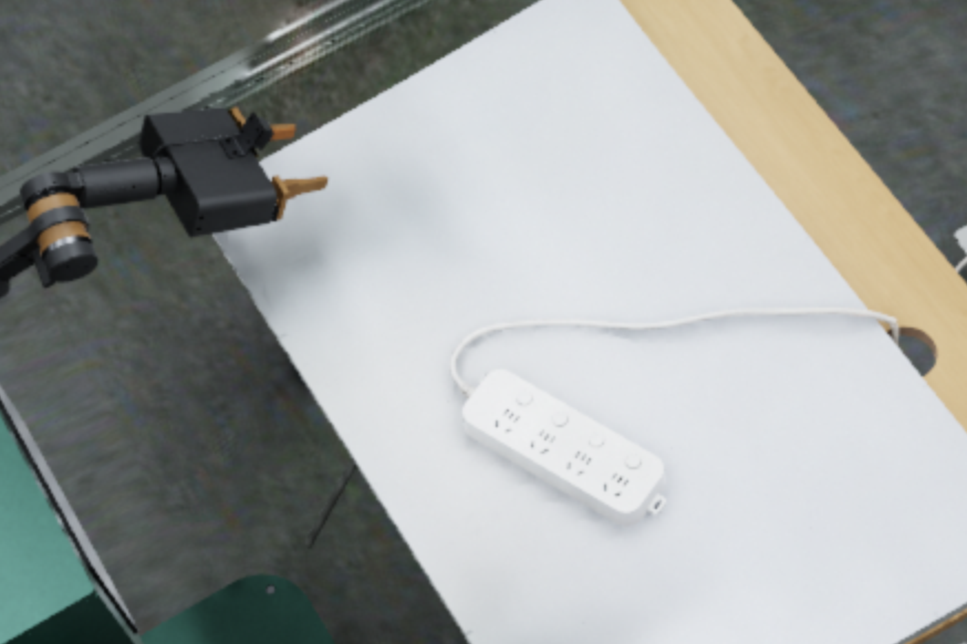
The longest side of the white power strip is approximately 0.2 m.
The depth at the white power strip is 2.0 m.
